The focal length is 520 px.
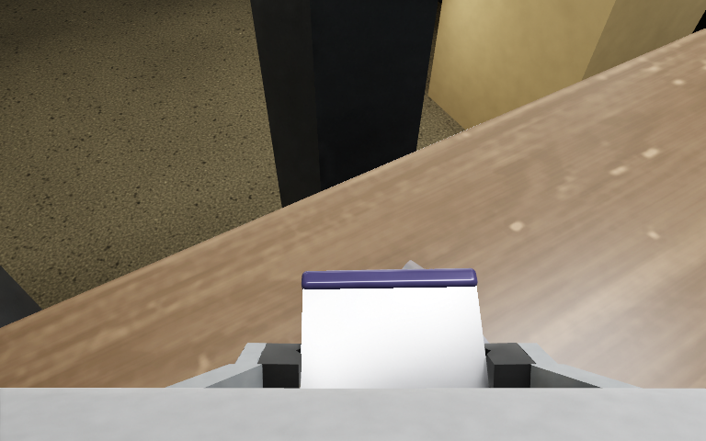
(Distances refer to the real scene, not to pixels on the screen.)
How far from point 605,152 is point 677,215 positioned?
4.8 cm

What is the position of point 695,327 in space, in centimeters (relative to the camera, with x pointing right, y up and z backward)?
(13.9, -4.3, -21.2)

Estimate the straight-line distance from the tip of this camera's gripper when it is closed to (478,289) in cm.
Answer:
9.6

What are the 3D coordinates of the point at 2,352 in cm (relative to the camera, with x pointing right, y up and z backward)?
(-13.6, -5.1, -20.3)

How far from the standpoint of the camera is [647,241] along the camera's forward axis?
239 mm

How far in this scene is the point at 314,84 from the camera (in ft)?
1.640

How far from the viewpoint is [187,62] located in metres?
1.843

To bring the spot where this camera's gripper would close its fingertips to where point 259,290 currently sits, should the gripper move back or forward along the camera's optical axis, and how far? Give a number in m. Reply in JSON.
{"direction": "forward", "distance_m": 0.084}

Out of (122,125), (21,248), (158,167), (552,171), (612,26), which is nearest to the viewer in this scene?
(552,171)

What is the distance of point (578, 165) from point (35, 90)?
192.3 centimetres

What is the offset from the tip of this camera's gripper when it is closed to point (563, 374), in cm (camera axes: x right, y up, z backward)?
(3.5, 0.7, 2.7)

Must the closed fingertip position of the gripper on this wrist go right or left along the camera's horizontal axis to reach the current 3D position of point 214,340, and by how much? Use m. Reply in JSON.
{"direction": "left", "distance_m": 0.064}

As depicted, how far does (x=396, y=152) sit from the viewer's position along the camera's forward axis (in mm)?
649

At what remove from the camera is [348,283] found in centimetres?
13.2

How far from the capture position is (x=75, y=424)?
7.2cm

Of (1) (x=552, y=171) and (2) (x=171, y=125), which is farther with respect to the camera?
(2) (x=171, y=125)

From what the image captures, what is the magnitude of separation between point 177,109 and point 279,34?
127.2 centimetres

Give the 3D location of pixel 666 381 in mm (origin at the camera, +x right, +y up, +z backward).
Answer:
(119, -61, -198)

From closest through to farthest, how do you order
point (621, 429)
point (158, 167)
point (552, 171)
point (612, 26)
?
point (621, 429) → point (552, 171) → point (612, 26) → point (158, 167)

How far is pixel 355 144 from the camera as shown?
0.595m

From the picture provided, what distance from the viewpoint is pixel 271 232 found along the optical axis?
0.239m

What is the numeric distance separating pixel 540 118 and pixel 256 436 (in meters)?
0.264

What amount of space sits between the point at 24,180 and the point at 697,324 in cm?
167.8

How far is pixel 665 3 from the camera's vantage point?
1.141 meters

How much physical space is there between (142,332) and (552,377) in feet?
0.524

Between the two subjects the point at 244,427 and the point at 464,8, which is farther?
the point at 464,8

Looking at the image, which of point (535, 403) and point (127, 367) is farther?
point (127, 367)
